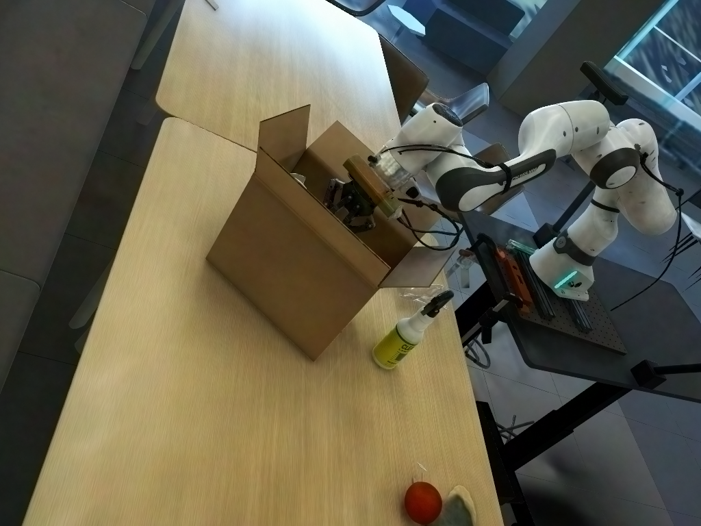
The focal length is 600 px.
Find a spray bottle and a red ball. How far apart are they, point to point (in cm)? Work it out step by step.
Spray bottle: at (394, 352), depth ~ 136.4 cm
Red ball: at (430, 505), depth ~ 112.6 cm
Difference across the image ~ 25.5 cm
Depth difference = 136.4 - 112.6 = 23.8 cm
Total distance = sqrt(difference across the image**2 + depth difference**2) = sqrt(25.5**2 + 23.8**2) = 34.9 cm
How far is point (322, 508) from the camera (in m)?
1.074
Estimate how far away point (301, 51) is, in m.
2.369
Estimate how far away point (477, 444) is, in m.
1.404
